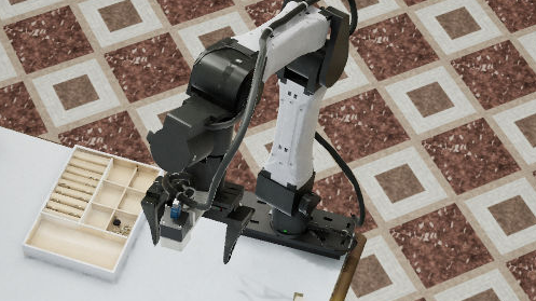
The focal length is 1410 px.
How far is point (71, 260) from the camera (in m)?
2.191
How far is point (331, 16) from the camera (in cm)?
190.0
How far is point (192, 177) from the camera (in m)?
1.776
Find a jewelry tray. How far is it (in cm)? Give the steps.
Location: (113, 201)
Edges: (49, 191), (137, 231)
Apparent size = √((137 − 49)² + (231 − 191)²) = 97 px
True size ≈ 16.2 cm
Depth = focal length × true size ÷ apparent size = 1410 × 16.2 ÷ 97 = 235.5 cm
